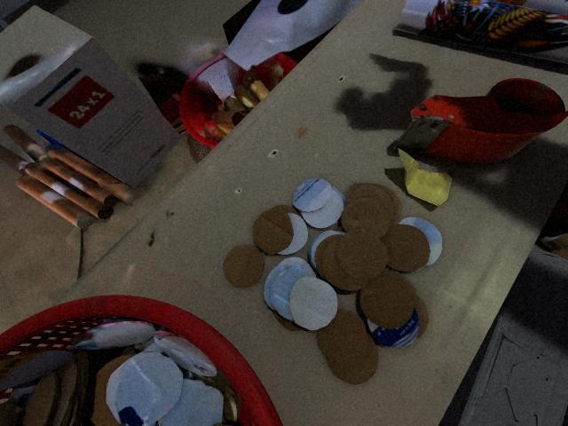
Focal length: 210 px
The distance from the yellow paper scrap at x=418, y=187 to the spot at x=34, y=351 is 0.39 m.
From the look of it, the yellow paper scrap at x=418, y=187 is 0.26 m from the camera.
The distance between the lens and the white cardboard disc at x=308, y=292 is 0.22 m.
From the camera's viewpoint, the farther of the spot at x=437, y=297 and the spot at x=287, y=104 is the spot at x=287, y=104.
Seen from the camera, the spot at x=103, y=351 lies at a depth of 0.19 m.
The depth at the spot at x=204, y=399 is 0.18 m.
The depth of the spot at x=163, y=358 is 0.18 m.
The spot at x=34, y=351 has a depth from the camera of 0.14 m.
